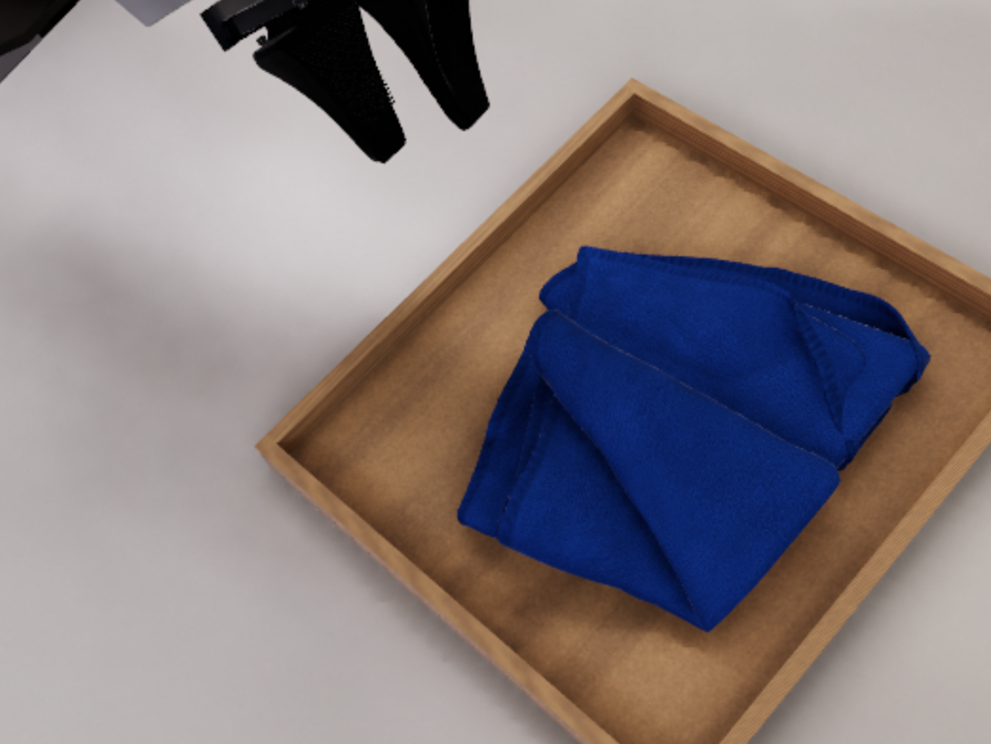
1. Tell me if the blue towel would slide into a 8 cm opening without touching the sides.
(A) Yes
(B) No
B
2. From where the camera stands, is the wooden tray wall at [805, 188] or the blue towel closer?
(A) the blue towel
(B) the wooden tray wall
A
3. What's the length of the vector from the wooden tray wall at [805, 188] to the blue towel at [703, 479]?
(A) 18.2 cm
(B) 11.7 cm
A
